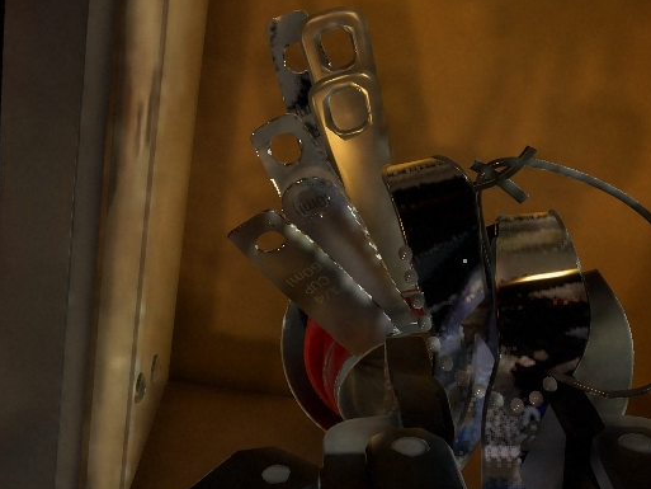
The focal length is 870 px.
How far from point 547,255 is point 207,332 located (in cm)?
23.6

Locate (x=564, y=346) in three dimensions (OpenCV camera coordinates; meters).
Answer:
(0.035, 0.015, 0.126)

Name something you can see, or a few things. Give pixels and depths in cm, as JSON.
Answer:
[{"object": "metal measuring utensil", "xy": [348, 18], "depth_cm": 25.2}, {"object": "measuring spoons", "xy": [499, 278], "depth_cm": 12.2}]

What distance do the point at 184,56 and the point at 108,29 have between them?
0.05m

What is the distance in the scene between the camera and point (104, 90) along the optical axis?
0.22 meters

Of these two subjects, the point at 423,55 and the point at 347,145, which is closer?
the point at 347,145

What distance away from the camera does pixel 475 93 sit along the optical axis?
0.31 metres

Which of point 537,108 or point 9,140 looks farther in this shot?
point 537,108

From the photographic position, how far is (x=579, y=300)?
12.2 cm

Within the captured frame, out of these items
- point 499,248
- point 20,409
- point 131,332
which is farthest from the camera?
point 131,332

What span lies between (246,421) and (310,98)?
13.6 cm

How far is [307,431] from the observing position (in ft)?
1.09

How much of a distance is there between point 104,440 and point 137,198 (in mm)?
77

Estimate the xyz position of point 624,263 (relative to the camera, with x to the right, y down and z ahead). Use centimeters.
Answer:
(11.5, 0.7, 33.4)

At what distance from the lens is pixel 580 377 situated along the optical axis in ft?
0.49

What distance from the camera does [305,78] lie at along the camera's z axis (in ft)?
0.88

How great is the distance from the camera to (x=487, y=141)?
31.7 centimetres

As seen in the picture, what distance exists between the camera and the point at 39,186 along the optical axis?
203 millimetres
